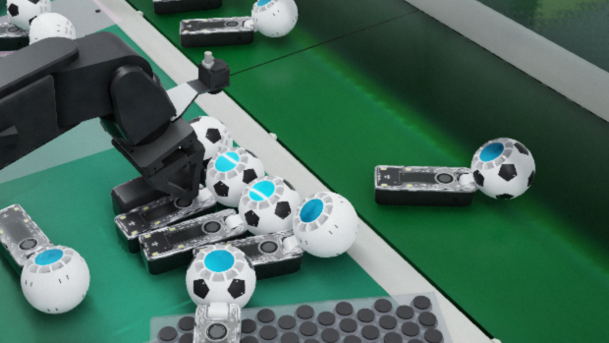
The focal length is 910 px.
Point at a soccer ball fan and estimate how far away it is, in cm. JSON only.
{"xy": [512, 174], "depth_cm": 94.1}
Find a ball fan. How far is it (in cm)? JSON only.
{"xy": [32, 256], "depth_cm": 88.7}
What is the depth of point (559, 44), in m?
1.258
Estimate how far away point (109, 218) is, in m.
1.005
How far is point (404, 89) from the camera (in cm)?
118.7
